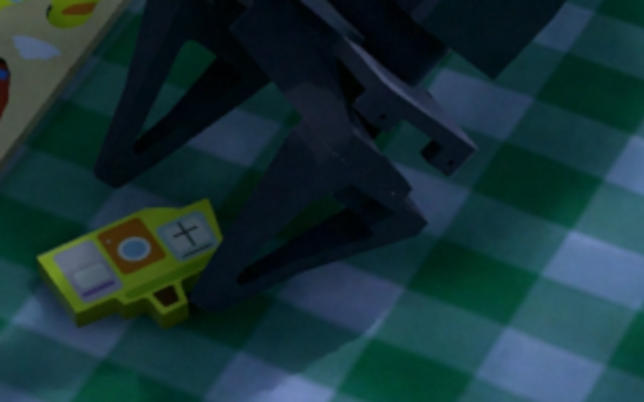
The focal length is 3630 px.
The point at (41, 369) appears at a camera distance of 1.22 meters.
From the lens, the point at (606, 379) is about 1.22 meters away.
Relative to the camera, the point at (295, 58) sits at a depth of 1.20 meters.
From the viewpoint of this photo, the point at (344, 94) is 1.24 meters away.
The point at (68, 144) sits 1.30 meters from the camera.
